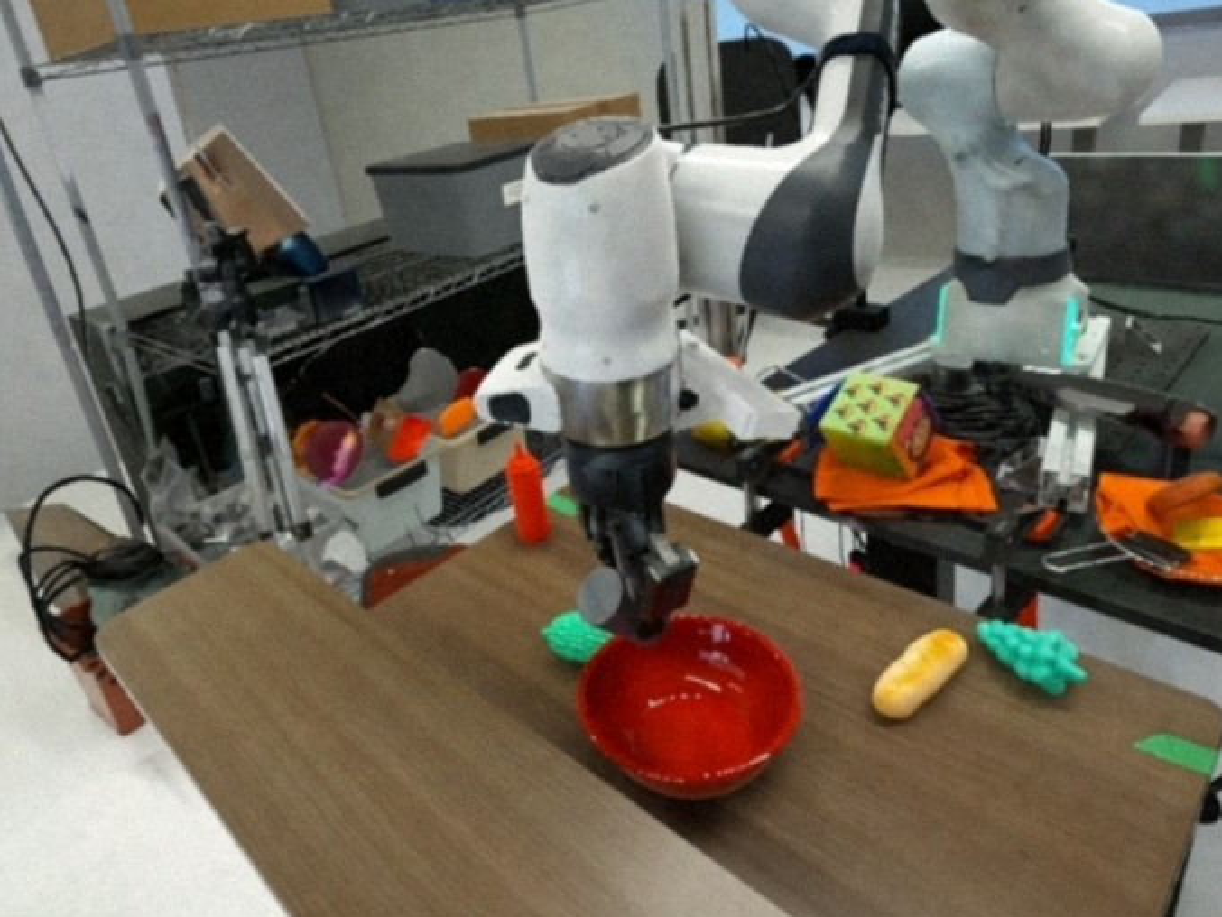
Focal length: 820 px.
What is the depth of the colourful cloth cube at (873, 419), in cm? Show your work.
True size ≈ 10.4 cm
Edge pixels: (861, 471), (884, 377)
Size in pixels = √((884 - 861)² + (471 - 377)²) = 97 px
Depth = focal length · true size / size in pixels = 820 · 10.4 / 97 = 87.9 cm
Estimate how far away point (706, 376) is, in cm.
54.6
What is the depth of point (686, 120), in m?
1.007
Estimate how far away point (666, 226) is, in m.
0.446
